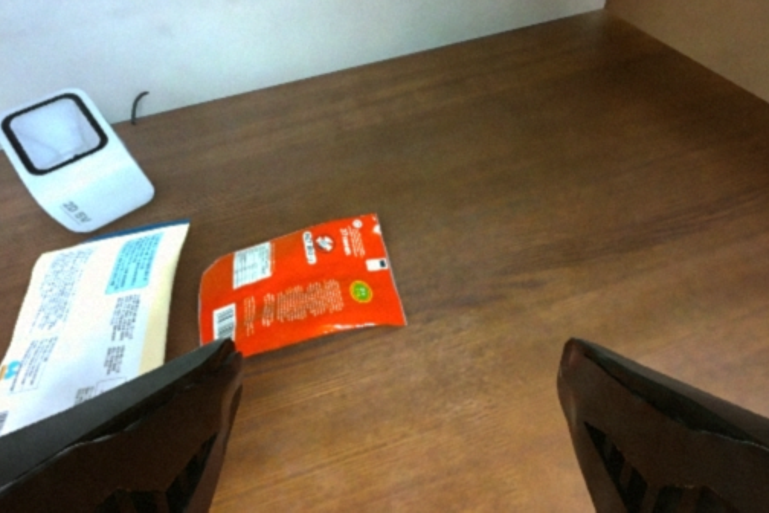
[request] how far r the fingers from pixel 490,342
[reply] ~22.0cm
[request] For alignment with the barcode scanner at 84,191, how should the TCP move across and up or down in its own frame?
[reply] 29.9cm to the left, then 3.8cm down
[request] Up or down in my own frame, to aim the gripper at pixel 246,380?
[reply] down
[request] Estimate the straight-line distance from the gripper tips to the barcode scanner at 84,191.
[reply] ~41.4cm
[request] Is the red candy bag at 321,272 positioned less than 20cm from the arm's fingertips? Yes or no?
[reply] no
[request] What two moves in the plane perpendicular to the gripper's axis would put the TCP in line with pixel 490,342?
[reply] 7.1cm to the right, then 12.4cm down
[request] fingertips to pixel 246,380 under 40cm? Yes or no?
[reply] yes
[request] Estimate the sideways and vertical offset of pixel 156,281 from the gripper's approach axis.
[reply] 19.7cm to the left, then 9.3cm down
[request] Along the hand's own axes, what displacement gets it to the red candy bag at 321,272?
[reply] 6.3cm to the left, then 8.9cm down, then 21.3cm forward
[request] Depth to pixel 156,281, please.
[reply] ~30.8cm
